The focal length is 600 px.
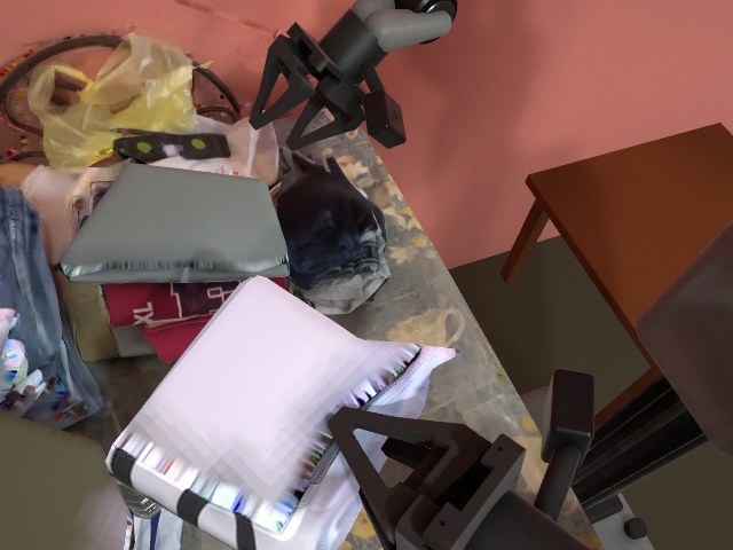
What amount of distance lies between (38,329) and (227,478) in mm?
353

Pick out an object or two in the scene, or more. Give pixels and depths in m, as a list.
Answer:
- folded blue jeans [23, 339]: 0.549 m
- yellow plastic bag [83, 124]: 0.801 m
- black strip [214, 143]: 0.844 m
- folded grey shirt [168, 232]: 0.687 m

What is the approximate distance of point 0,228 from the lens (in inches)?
22.69

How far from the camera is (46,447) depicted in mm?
470

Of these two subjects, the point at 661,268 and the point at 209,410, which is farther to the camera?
the point at 661,268

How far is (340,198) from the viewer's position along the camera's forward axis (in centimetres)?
75.8

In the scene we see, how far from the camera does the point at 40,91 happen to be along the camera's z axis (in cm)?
80.4

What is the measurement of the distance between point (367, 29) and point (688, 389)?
0.480m

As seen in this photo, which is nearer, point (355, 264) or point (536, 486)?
point (536, 486)

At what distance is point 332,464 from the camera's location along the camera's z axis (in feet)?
1.098

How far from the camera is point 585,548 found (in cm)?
27.8

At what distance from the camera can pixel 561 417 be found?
1.056ft

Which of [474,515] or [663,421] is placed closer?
[474,515]

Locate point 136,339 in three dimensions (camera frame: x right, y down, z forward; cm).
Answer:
(-28.6, 8.1, 74.3)

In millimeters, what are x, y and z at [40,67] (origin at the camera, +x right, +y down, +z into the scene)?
(-441, -281, 808)

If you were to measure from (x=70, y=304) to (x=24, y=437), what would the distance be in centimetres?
33.7

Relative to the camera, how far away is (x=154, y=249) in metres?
0.674

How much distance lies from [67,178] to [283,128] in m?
0.341
